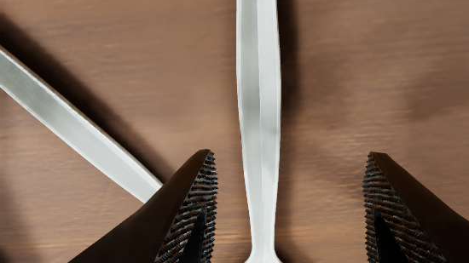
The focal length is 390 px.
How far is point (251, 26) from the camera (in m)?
0.09
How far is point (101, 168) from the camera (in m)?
0.12
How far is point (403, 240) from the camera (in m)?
0.07
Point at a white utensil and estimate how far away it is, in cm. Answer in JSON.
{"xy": [254, 144], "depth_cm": 11.3}
